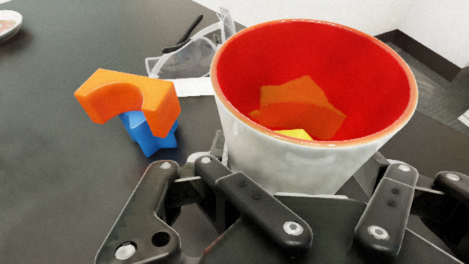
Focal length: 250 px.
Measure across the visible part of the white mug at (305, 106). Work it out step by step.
Actual span ≈ 7.7 cm
Edge pixels: (217, 107), (416, 105)
Apparent span = √((416 − 217)² + (107 − 105)²) = 199 px
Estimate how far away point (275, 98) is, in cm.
17.5
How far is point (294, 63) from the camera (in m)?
0.155
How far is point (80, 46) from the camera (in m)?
0.325
